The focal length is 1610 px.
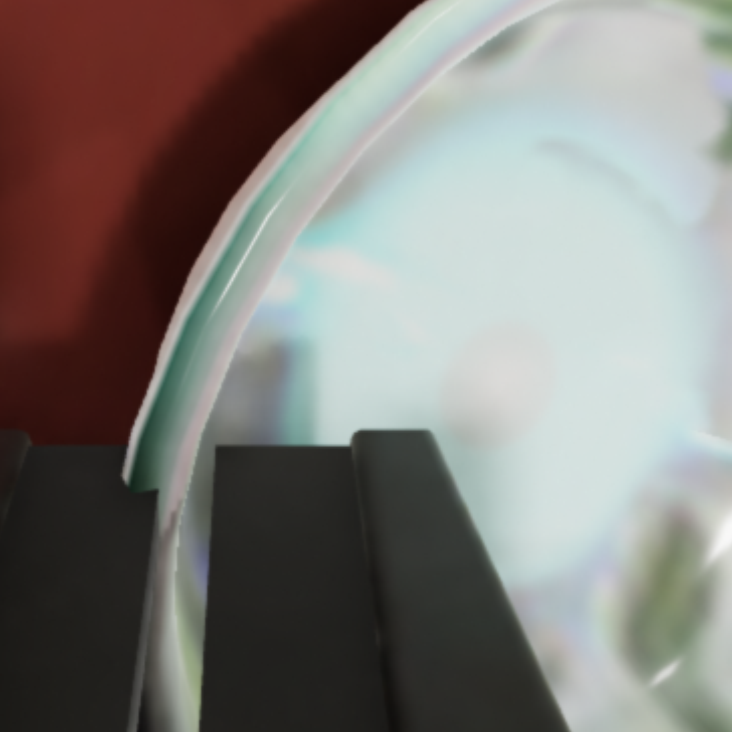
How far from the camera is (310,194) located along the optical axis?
8.2 cm

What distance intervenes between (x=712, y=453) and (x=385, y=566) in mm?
72

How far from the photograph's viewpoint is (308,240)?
0.116 m

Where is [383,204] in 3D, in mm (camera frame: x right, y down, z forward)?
(1, -12, 119)

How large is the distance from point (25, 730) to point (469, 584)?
2.1 centimetres

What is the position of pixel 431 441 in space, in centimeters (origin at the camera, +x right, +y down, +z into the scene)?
(0.4, 0.4, 8.8)

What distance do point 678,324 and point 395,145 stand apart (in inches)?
1.33

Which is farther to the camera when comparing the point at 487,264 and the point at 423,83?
the point at 487,264

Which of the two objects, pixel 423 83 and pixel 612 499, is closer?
pixel 423 83

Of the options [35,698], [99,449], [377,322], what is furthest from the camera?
[377,322]

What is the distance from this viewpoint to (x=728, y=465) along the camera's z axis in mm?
142

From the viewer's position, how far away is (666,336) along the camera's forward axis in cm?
13.6

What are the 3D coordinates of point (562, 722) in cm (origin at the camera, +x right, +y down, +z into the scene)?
(0.8, 1.4, 6.5)

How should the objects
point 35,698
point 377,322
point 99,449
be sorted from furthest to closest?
point 377,322, point 99,449, point 35,698

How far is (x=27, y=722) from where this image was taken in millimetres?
65

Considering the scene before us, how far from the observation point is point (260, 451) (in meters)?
0.089

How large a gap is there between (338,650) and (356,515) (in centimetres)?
1.3

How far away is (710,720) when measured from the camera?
138 millimetres

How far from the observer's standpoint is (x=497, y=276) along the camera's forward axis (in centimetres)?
12.7

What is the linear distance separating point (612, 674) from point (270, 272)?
0.069m

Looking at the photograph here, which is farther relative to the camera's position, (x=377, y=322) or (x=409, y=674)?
(x=377, y=322)

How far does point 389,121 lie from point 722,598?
7.2cm

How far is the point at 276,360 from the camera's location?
0.119 meters
